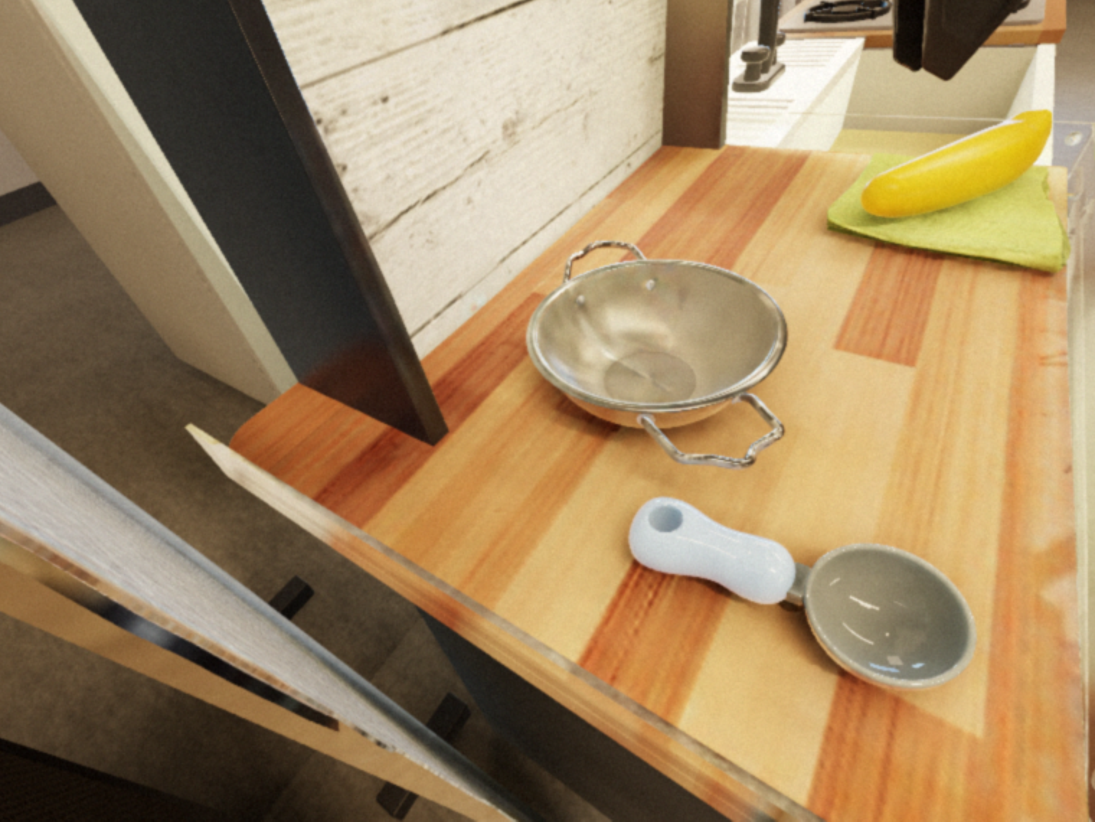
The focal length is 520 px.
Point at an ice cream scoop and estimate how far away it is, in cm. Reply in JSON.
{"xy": [906, 609], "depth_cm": 13.6}
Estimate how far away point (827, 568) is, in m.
0.141
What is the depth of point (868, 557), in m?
0.140
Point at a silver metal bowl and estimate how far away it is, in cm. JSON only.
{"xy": [640, 325], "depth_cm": 24.1}
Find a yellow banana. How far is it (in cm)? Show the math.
Position in the image: (917, 183)
Endpoints: (950, 144), (974, 198)
Apparent span = sqrt((974 - 950)^2 + (198 - 144)^2) = 59 px
Real span ≈ 3.0 cm
Depth = focal length * real span / apparent span = 520 * 3.0 / 59 = 26.4 cm
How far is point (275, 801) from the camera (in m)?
0.584
